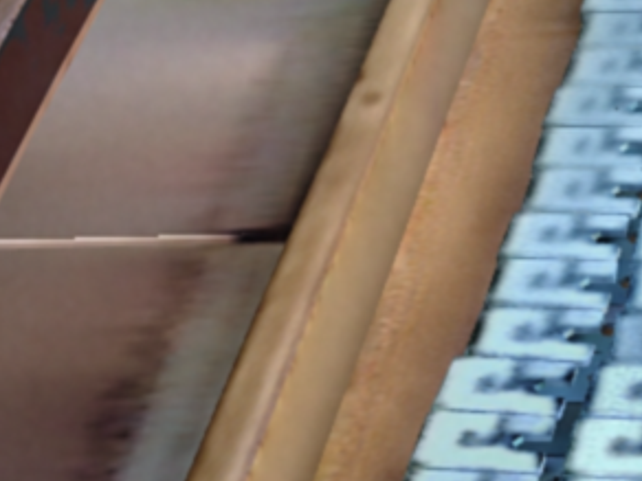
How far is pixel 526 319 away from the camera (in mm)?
701

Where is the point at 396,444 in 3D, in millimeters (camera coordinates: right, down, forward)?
(19, 52, 714)

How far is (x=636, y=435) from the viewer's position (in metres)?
0.65

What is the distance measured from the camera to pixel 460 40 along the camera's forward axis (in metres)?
0.88

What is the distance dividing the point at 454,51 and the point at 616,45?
6.5 centimetres

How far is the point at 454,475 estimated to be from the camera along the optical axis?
64.8cm

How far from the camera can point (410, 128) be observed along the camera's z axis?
80.6 centimetres

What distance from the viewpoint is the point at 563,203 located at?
746 millimetres

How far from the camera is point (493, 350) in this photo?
27.19 inches

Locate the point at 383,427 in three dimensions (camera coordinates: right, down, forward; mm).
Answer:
(16, 48, 722)

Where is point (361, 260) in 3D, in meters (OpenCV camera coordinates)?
(0.011, 0.005, 0.751)

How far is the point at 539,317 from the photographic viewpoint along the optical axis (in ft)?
2.30

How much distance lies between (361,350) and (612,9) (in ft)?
0.49

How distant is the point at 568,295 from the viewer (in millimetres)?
708

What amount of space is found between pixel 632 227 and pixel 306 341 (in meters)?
0.13
